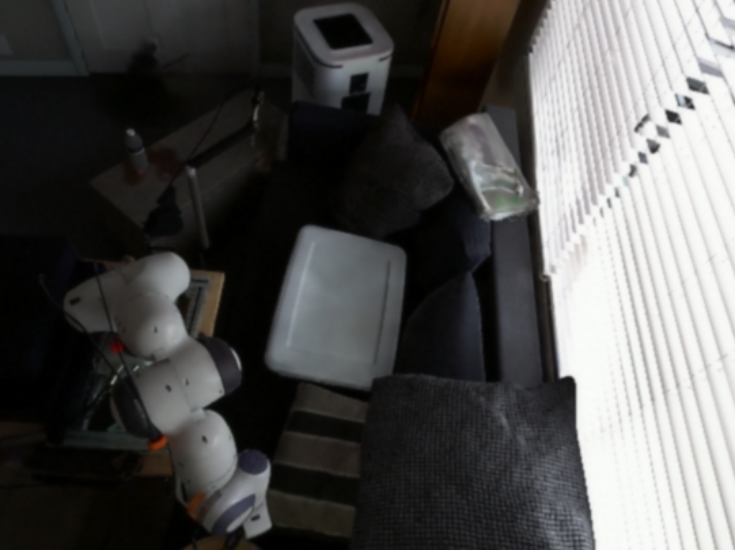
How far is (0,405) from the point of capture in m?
1.271

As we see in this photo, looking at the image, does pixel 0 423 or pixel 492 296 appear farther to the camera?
pixel 492 296

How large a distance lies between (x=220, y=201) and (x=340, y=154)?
584 millimetres

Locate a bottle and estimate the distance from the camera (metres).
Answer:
(129, 139), 2.118 metres

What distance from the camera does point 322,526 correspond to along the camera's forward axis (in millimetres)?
1460

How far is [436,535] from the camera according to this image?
3.782 ft

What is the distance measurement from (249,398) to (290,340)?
23.9 cm

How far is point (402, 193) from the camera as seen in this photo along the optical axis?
6.159 feet

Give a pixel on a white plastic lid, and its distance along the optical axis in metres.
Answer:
(344,321), 1.810 metres

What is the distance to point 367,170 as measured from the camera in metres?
1.996

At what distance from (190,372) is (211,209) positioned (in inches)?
62.23

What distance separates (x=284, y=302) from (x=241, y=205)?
3.057 ft

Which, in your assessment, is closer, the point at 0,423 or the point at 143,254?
the point at 0,423

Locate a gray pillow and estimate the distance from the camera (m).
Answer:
[370,190], 1.979 m

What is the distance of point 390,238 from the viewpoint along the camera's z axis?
7.177ft

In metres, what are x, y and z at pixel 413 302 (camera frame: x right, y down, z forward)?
(0.178, 0.103, 2.041)

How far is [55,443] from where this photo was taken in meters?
1.293

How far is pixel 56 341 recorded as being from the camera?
136.8 centimetres

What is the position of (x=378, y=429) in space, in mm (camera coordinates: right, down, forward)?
(28, 394, 1370)

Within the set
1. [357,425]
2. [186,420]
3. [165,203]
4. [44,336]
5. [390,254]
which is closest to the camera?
[186,420]
